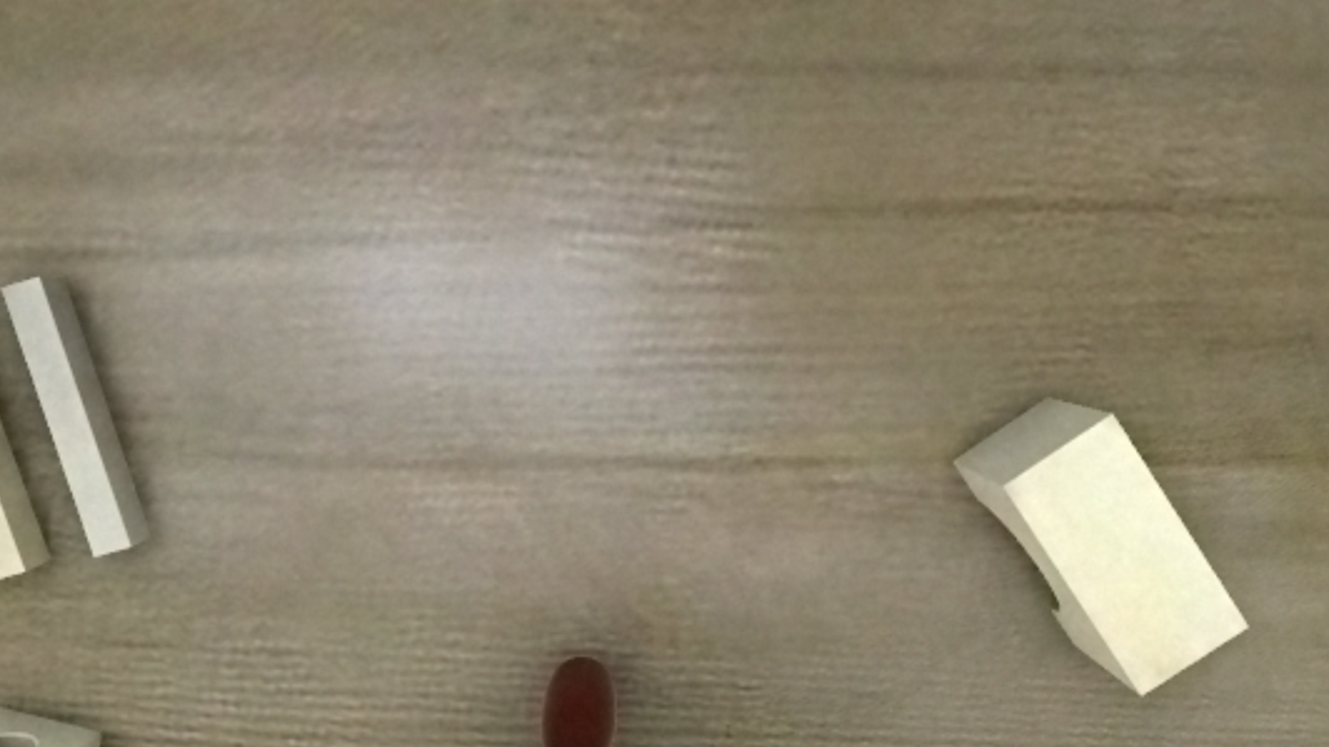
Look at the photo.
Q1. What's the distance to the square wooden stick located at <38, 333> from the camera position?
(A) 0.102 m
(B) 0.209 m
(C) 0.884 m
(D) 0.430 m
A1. (B) 0.209 m

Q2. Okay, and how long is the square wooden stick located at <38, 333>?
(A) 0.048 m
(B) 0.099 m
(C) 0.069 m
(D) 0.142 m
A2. (C) 0.069 m

